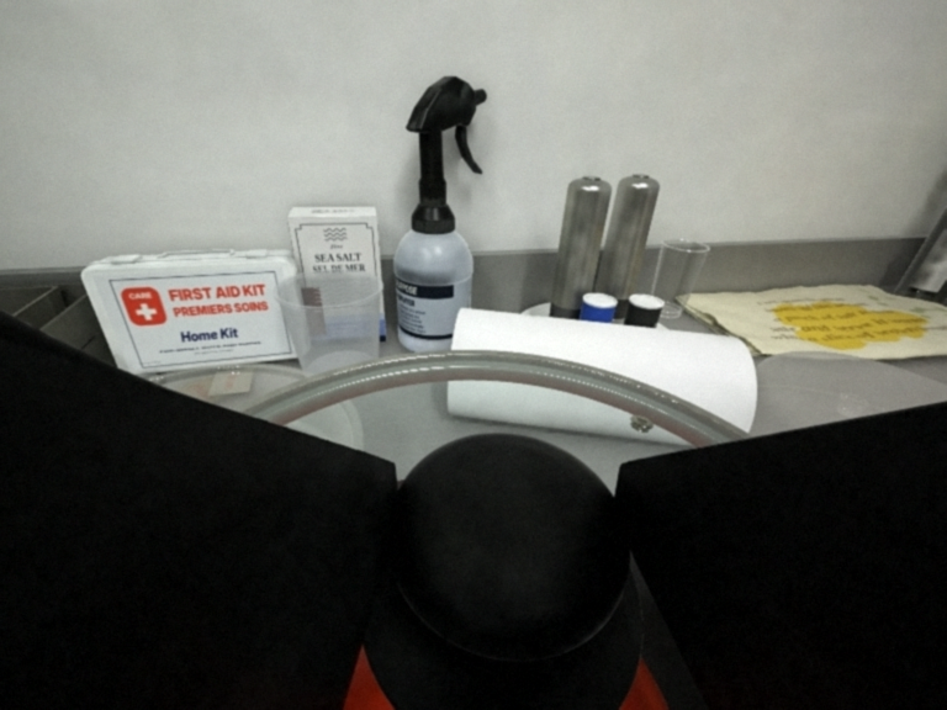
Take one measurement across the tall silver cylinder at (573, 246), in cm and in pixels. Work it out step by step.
Physical size ≈ 4.9 cm
Edge pixels: (558, 244), (599, 251)
Size in the image = √((599 - 558)² + (251 - 244)²) = 42 px
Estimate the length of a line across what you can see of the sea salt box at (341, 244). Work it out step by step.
Physical size ≈ 9.8 cm
Edge pixels: (292, 244), (379, 244)
Size in the image = 379 - 292 = 87 px
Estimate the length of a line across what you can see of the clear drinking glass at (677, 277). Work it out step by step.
Physical size ≈ 12.7 cm
Edge pixels: (668, 317), (687, 240)
Size in the image = √((687 - 668)² + (317 - 240)²) = 79 px
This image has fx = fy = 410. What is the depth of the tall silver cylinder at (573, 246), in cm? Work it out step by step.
Depth = focal length · physical size / size in the image = 410 · 4.9 / 42 = 47.8 cm
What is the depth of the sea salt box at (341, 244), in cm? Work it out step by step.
Depth = focal length · physical size / size in the image = 410 · 9.8 / 87 = 46.2 cm
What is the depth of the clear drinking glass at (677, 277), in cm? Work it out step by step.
Depth = focal length · physical size / size in the image = 410 · 12.7 / 79 = 65.9 cm
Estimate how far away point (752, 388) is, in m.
0.36
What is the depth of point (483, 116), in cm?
51.8
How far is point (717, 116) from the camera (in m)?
0.59
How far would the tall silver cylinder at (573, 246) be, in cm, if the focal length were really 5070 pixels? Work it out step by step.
Depth = focal length · physical size / size in the image = 5070 · 4.9 / 42 = 591.5 cm
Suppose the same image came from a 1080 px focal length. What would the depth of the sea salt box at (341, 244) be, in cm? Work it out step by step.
Depth = focal length · physical size / size in the image = 1080 · 9.8 / 87 = 121.7 cm
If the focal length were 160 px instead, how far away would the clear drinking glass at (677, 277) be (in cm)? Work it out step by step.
Depth = focal length · physical size / size in the image = 160 · 12.7 / 79 = 25.7 cm
